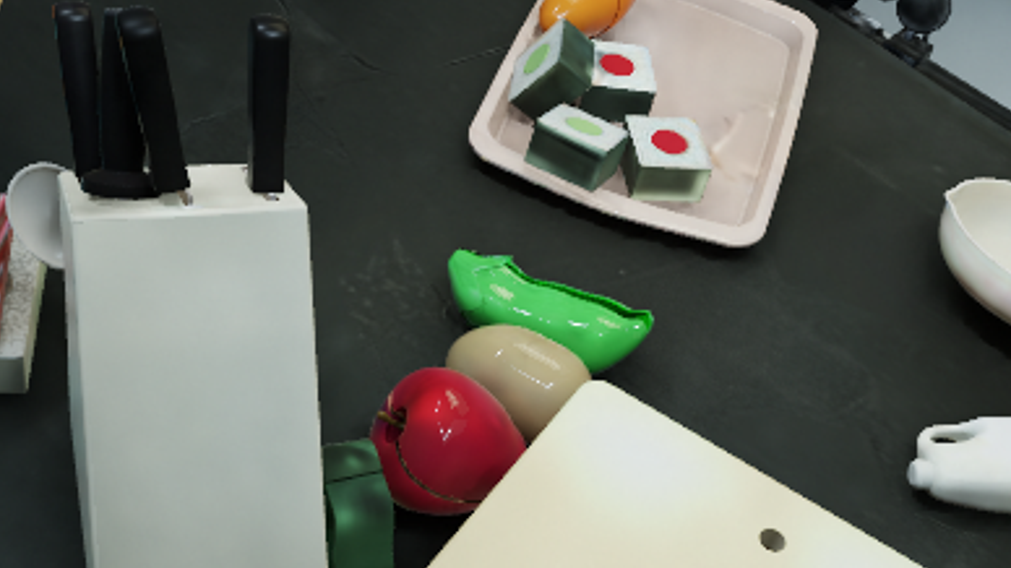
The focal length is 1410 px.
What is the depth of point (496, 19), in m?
0.759
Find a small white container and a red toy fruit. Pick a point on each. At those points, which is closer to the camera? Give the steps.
Small white container: pixel (991, 472), depth ≈ 58.0 cm
Red toy fruit: pixel (446, 420), depth ≈ 49.7 cm
Depths: 49.7 < 58.0
Answer: red toy fruit
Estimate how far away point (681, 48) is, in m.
0.777
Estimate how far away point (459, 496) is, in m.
0.503
